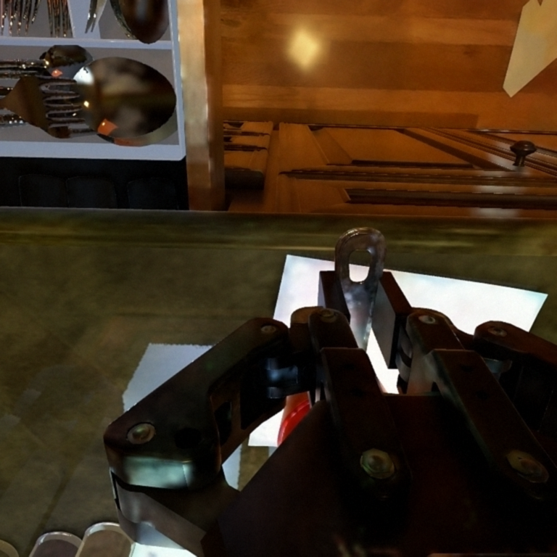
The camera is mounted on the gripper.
I want to know how far the drawer @ (x=200, y=97) is from the camera. Measure in mm.
292
I want to know how far the small measuring cup @ (x=362, y=292) is from the camera. Measure in mm.
160
The point at (x=389, y=346) and the point at (x=44, y=100): which is further from the camera?
point at (x=44, y=100)
Which has the larger distance to the camera, the metal utensil @ (x=28, y=87) or the point at (x=376, y=384)?
metal utensil @ (x=28, y=87)
Does the point at (x=124, y=68) fall at a range of less than 150 mm from the camera? Return a boolean.
False
What's the distance from my viewpoint to the point at (x=147, y=458) in mm?
78
Not the pixel distance, the real one: how far is the drawer @ (x=200, y=97) from the metal utensil @ (x=28, y=87) in mm?
137
distance from camera to the point at (x=332, y=294) in mm?
147
